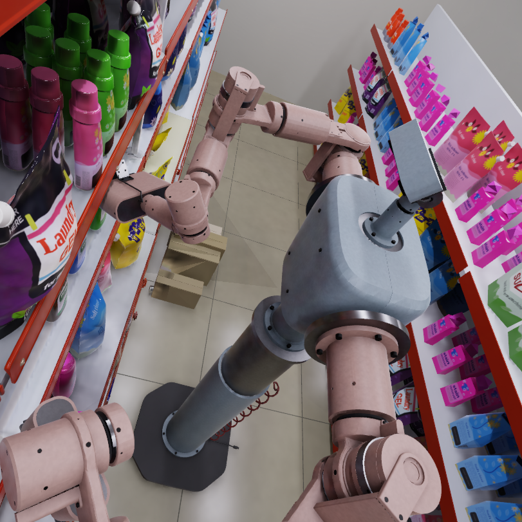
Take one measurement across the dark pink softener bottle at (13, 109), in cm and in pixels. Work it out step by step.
Actual size ≈ 16.0 cm
Opposite edges: (6, 54), (22, 170)
Size in pixels = √((22 − 6)² + (170 − 54)²) = 117 px
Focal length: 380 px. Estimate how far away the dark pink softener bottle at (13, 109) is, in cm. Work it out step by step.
Distance from the camera = focal length × actual size ÷ size in pixels = 380 × 16.0 ÷ 117 = 52.0 cm
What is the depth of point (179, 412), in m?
1.519
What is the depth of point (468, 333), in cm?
161.5
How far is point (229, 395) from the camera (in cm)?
111.5
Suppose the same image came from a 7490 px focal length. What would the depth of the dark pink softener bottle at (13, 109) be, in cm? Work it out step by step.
Distance from the camera = focal length × actual size ÷ size in pixels = 7490 × 16.0 ÷ 117 = 1024.3 cm
